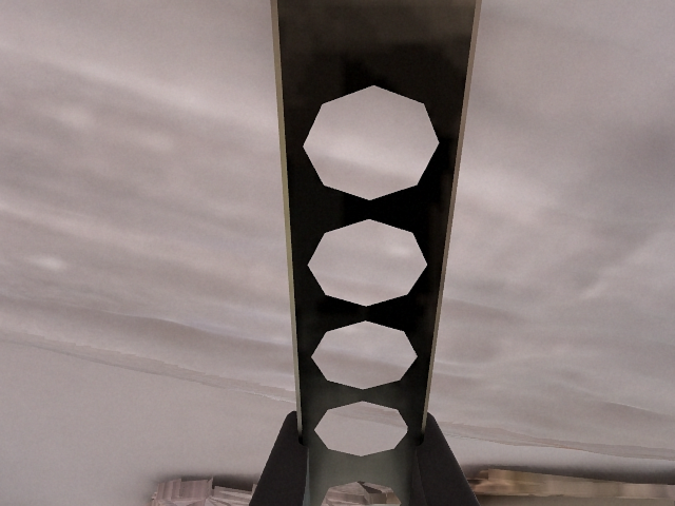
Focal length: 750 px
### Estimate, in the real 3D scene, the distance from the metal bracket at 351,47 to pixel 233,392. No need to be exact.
About 0.19 m

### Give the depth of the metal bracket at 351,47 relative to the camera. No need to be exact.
About 0.06 m

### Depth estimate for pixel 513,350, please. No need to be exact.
About 0.19 m

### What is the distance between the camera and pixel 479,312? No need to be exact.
About 0.18 m

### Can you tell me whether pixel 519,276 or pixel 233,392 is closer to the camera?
Pixel 519,276

